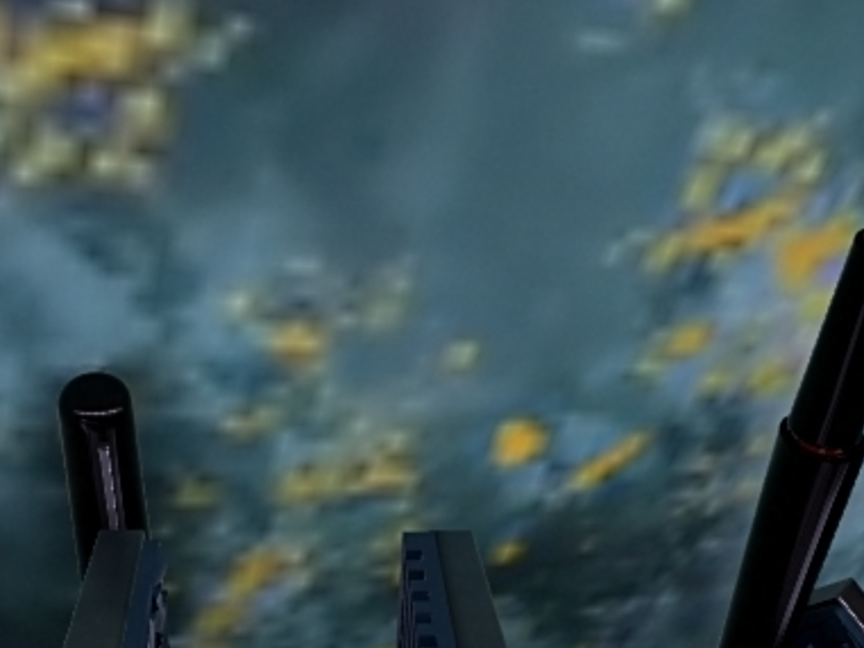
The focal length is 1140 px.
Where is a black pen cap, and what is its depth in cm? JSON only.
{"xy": [85, 438], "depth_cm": 15.1}
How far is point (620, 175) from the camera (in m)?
0.163
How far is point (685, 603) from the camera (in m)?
0.227
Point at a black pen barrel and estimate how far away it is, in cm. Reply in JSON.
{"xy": [767, 608], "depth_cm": 17.1}
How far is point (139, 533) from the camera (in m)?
0.145
